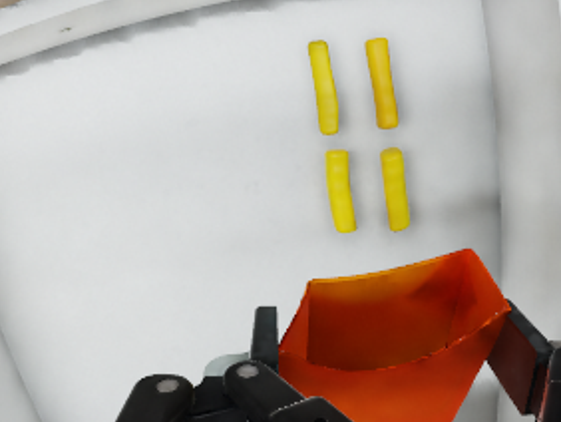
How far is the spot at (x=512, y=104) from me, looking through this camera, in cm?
Approx. 28.4 centimeters
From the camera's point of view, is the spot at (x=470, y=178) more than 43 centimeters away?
No
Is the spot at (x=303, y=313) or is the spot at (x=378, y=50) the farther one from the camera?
The spot at (x=378, y=50)
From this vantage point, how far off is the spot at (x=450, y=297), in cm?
Approx. 18.3 centimeters
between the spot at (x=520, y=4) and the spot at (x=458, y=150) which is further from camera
The spot at (x=458, y=150)
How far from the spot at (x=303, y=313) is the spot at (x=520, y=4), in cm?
Approx. 20.1 centimeters
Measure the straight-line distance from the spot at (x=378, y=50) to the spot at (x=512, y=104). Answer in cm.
Approx. 8.3 centimeters
